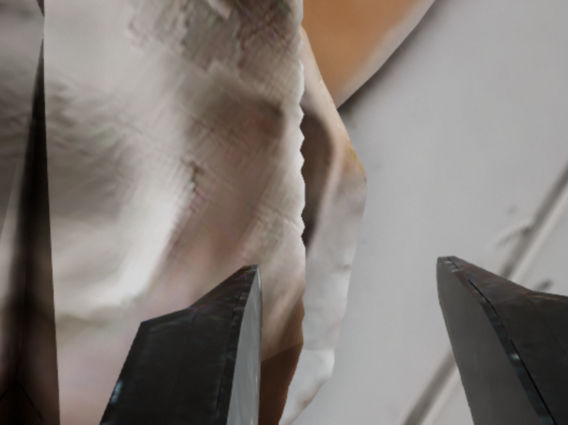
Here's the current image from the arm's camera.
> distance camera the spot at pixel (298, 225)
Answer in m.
Around 0.151 m.
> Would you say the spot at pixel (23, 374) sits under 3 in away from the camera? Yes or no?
No.
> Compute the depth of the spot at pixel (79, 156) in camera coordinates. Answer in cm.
Around 11.2 cm.
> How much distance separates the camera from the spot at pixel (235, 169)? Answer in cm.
Around 13.5 cm.
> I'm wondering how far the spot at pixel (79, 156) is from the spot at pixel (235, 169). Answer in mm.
Around 30 mm.
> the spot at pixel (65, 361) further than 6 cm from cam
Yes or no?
Yes.
